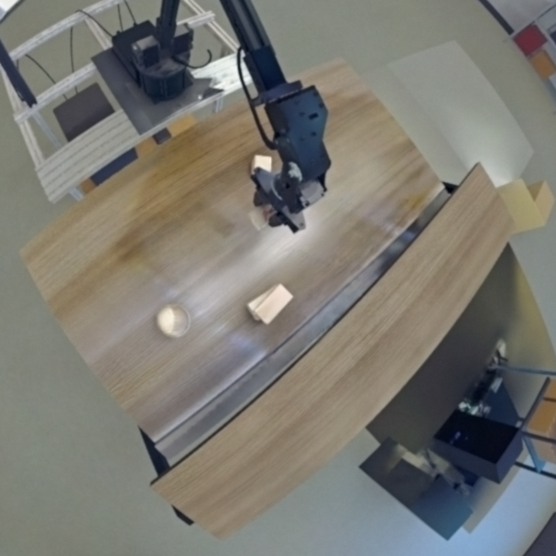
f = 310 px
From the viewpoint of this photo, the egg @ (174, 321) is 41 centimetres away.
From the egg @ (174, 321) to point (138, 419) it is 21 centimetres.
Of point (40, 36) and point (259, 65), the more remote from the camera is point (40, 36).
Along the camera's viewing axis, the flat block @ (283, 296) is 48 centimetres out.
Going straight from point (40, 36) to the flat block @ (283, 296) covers 81 centimetres.
